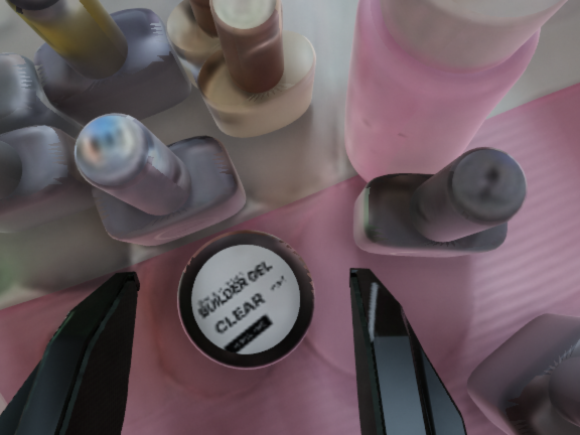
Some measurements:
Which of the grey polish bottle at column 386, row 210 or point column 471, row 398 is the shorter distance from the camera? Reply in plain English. The grey polish bottle at column 386, row 210 is the nearer one.
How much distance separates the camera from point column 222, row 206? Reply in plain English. Roughly 0.150 m.
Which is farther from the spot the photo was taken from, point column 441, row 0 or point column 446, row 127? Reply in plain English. point column 446, row 127
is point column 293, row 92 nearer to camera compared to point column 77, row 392 No
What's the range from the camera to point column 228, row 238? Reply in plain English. About 0.145 m.
